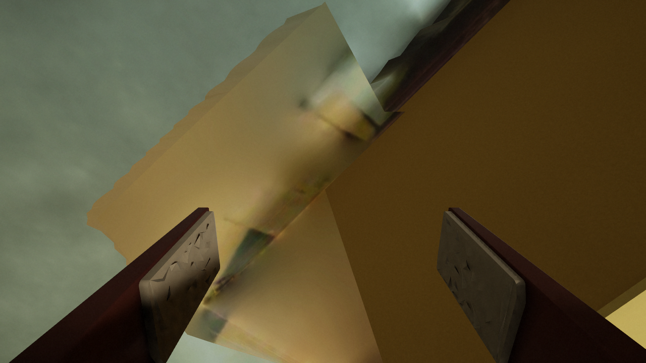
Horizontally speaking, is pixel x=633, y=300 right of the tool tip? yes
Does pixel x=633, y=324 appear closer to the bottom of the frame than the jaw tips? yes
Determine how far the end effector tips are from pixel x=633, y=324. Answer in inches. 12.9in
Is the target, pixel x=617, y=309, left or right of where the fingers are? right
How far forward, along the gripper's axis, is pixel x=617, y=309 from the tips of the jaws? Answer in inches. 4.4in
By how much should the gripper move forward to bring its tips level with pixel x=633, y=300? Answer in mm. 113mm
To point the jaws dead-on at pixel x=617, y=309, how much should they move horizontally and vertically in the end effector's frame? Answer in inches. right 9.6in / down 4.9in
